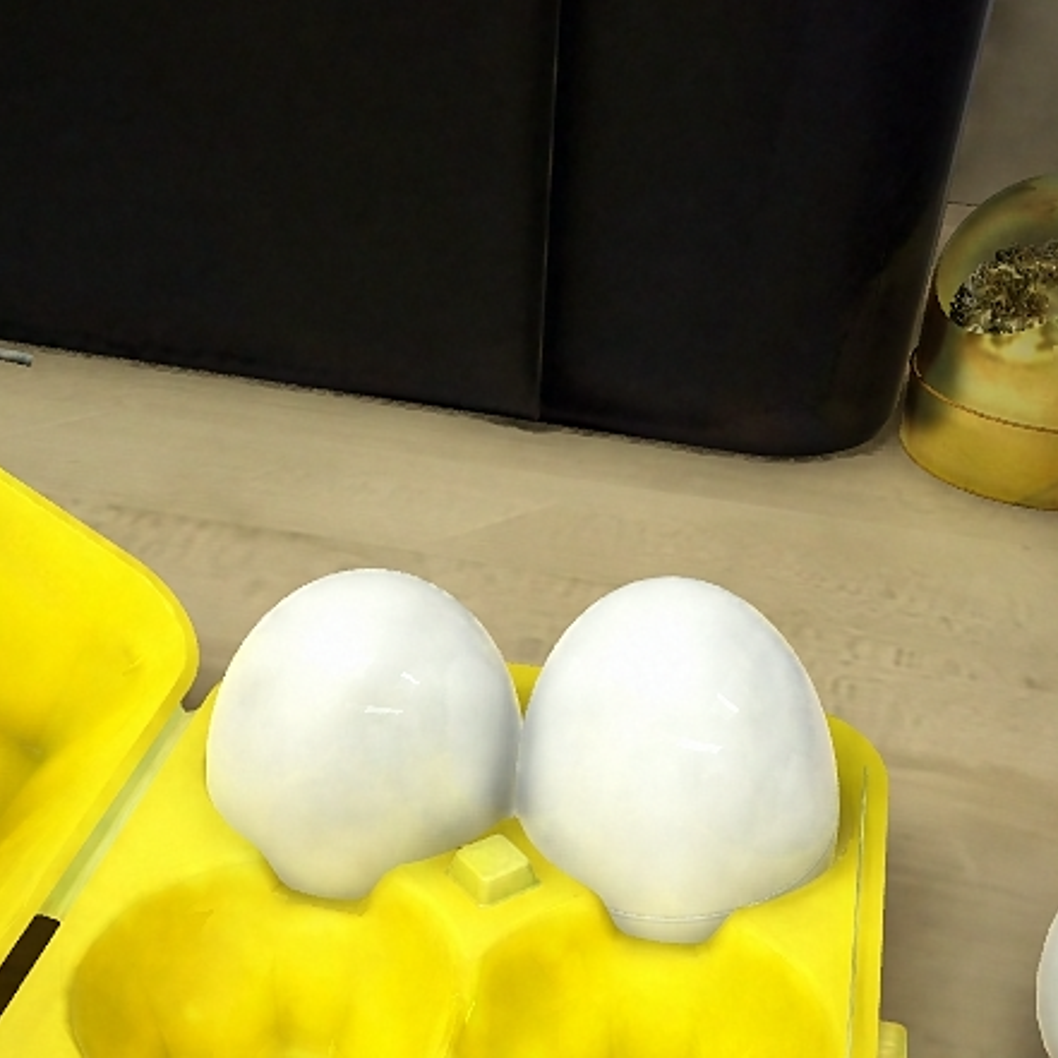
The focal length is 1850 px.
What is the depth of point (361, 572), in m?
0.249
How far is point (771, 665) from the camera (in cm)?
24.1
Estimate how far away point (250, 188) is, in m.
0.439
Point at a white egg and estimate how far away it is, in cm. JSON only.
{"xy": [711, 704], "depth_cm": 23.4}
